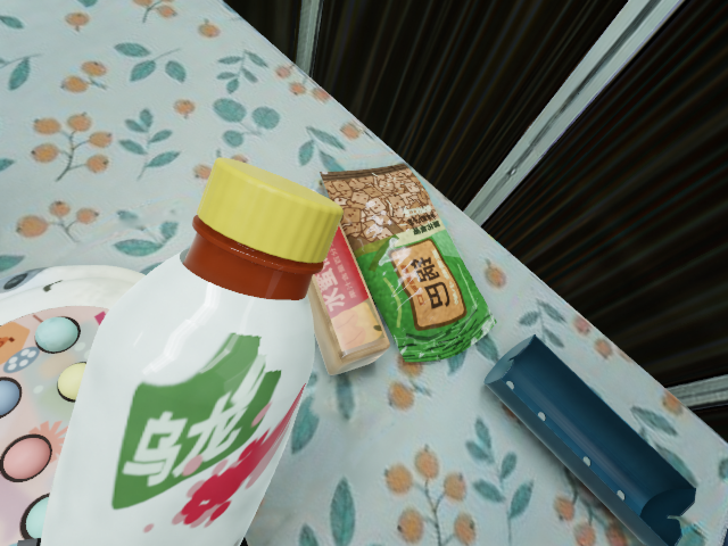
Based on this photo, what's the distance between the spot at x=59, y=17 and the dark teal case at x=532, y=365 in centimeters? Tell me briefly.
Somewhere around 60.3 cm.
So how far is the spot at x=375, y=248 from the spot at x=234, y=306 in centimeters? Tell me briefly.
Roughly 28.6 cm.
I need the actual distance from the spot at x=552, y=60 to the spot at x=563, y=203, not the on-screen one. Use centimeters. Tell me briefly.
Around 26.1 cm.
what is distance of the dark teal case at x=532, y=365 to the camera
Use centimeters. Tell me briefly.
37.5 cm.
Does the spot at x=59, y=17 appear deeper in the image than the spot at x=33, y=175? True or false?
True.
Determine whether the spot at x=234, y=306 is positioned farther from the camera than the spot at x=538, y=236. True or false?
False.
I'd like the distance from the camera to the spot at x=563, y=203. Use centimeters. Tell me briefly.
Somewhere near 82.0 cm.
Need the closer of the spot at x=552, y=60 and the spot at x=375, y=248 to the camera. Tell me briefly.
The spot at x=375, y=248.
